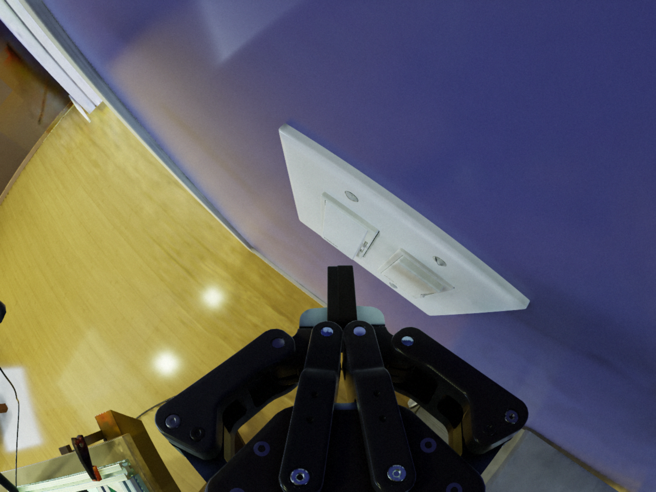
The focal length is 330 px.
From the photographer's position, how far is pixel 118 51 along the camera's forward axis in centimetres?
18.2

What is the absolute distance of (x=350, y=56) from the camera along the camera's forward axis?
0.235ft

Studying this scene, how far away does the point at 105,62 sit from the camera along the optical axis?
9.35 inches

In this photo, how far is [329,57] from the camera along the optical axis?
0.077 meters

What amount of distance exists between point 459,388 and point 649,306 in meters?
0.068

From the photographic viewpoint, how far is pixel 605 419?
159mm

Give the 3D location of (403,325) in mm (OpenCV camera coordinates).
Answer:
(98, 103, 406)

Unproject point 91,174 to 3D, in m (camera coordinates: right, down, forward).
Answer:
(-1.365, -0.413, 1.502)

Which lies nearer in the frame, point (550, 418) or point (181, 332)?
point (550, 418)

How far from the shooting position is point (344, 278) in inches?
5.83

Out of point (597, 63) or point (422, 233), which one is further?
point (422, 233)

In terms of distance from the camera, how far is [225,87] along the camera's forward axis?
0.439 feet

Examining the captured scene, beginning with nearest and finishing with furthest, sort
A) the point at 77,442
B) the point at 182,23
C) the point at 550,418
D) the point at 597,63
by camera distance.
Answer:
1. the point at 597,63
2. the point at 182,23
3. the point at 550,418
4. the point at 77,442

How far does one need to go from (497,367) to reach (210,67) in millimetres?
307

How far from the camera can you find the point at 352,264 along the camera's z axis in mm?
289

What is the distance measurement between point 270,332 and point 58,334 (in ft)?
6.200

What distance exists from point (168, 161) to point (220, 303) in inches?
34.70
